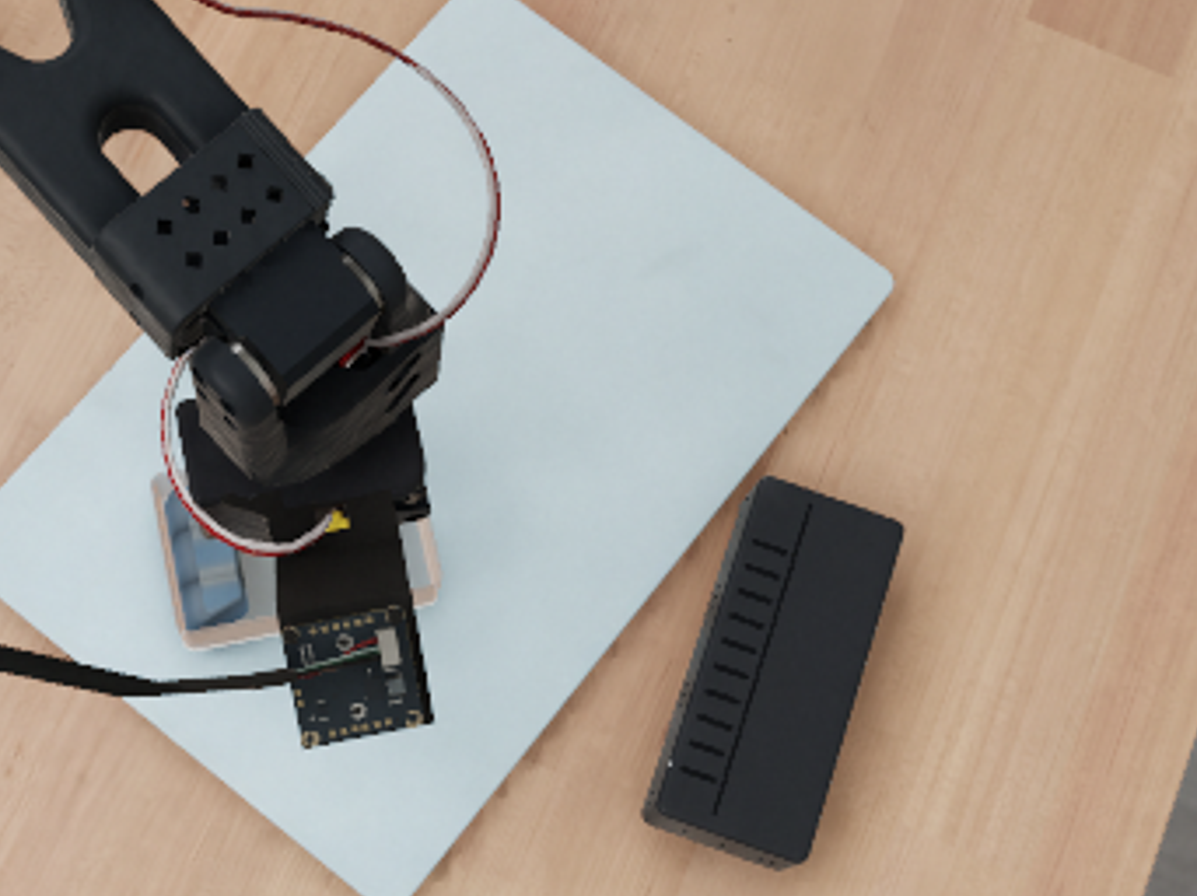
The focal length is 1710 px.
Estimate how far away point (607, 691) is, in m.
0.585
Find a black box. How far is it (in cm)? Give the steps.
Pixel: (771, 782)
Opposite edges: (720, 850), (832, 497)
Apparent size = sqrt((832 - 720)**2 + (850 - 497)**2) = 370 px
True size ~ 12.4 cm
Distance = focal length * true size / apparent size = 1710 * 12.4 / 370 = 57.3 cm
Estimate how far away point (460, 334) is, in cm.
60.9
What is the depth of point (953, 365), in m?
0.621
